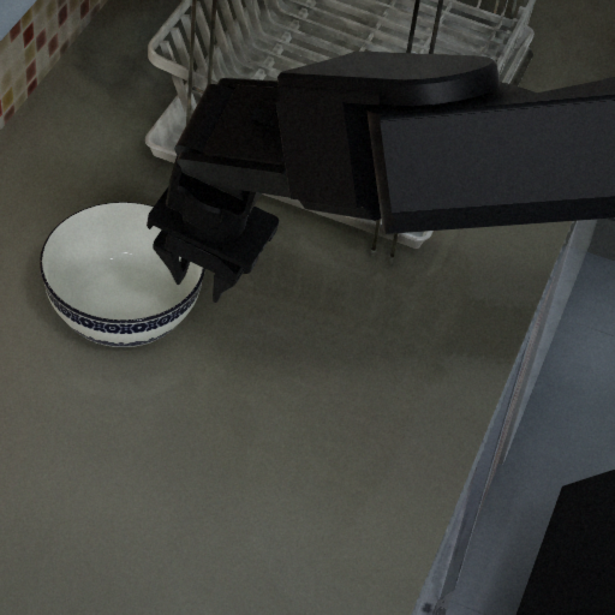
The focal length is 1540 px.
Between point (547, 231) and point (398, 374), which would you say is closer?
point (398, 374)

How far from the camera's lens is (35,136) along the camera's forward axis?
1634mm

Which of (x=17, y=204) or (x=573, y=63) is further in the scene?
(x=573, y=63)

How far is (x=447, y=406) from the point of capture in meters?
1.438

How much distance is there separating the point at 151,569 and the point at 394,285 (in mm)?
405

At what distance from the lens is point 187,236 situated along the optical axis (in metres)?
1.332

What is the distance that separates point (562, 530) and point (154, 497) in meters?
0.835

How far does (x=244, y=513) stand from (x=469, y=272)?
37.4 centimetres

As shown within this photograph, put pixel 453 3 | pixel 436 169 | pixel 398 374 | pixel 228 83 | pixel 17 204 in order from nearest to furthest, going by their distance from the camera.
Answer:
pixel 436 169 < pixel 228 83 < pixel 398 374 < pixel 17 204 < pixel 453 3

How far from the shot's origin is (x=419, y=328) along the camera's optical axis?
1.500 meters

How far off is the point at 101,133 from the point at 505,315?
476mm

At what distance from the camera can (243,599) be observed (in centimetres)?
128.5

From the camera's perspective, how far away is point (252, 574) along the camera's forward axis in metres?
1.302

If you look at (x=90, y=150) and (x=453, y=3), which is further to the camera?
(x=453, y=3)

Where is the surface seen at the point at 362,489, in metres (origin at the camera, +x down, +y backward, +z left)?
(0.162, -1.369, -0.049)

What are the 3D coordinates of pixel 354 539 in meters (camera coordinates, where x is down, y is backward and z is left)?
(0.202, -1.333, -0.041)

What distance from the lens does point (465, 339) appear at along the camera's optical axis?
149.5 centimetres

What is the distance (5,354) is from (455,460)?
0.430 m

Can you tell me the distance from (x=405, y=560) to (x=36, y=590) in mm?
314

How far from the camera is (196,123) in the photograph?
121.1cm

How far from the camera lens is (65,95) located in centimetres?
168.0

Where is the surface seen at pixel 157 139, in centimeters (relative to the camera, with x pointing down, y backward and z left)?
(-17.5, -160.8, 15.7)

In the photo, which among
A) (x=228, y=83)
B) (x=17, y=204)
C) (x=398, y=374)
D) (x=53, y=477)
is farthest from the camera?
(x=17, y=204)
